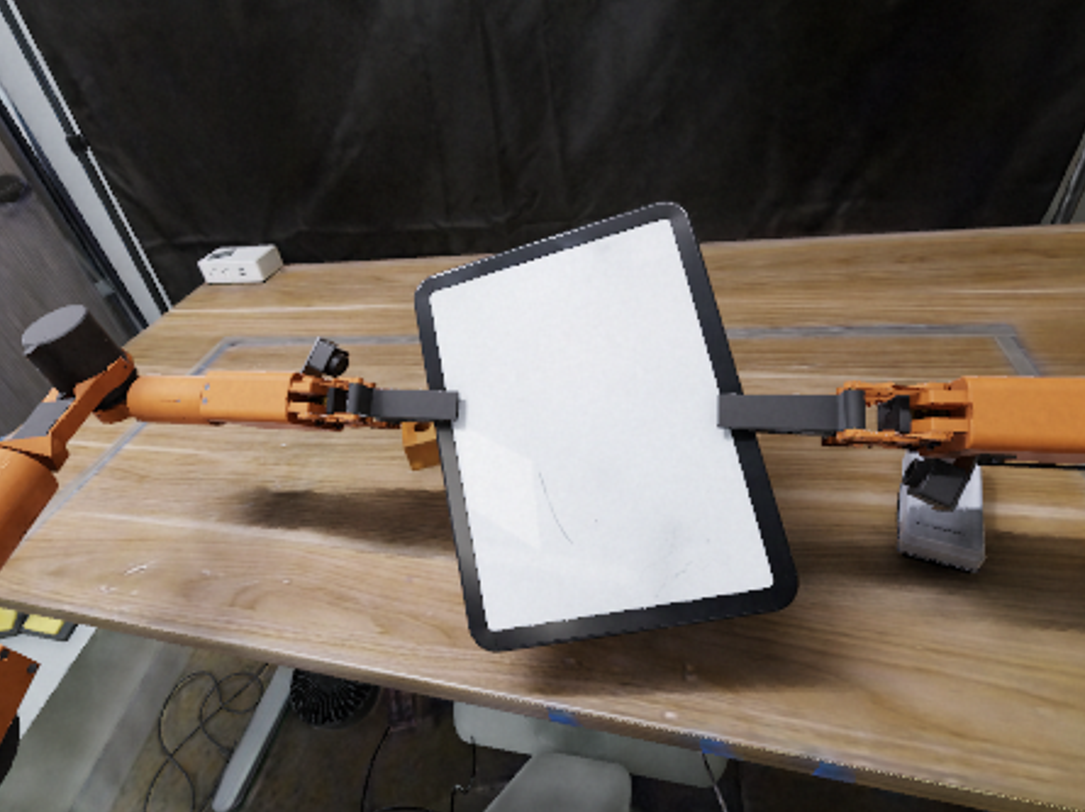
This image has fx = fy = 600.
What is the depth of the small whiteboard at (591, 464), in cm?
41.6
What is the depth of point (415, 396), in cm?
44.9
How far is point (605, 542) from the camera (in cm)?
39.9
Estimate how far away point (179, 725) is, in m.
1.397
